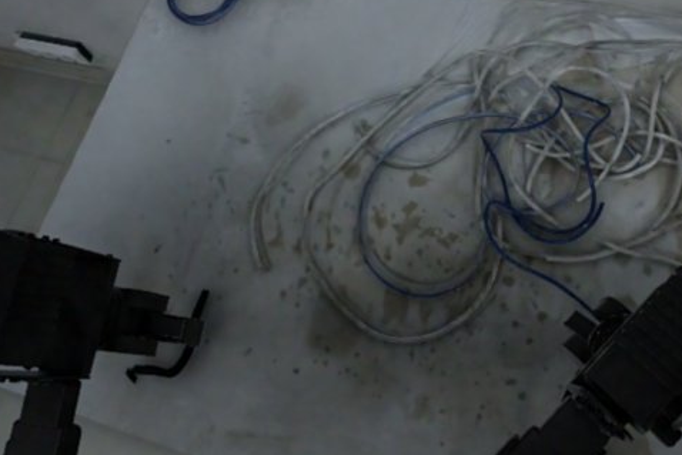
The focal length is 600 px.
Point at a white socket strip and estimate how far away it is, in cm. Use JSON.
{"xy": [73, 50], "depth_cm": 147.3}
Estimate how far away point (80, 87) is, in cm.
173.6
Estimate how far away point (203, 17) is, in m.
0.829
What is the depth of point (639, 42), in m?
0.700
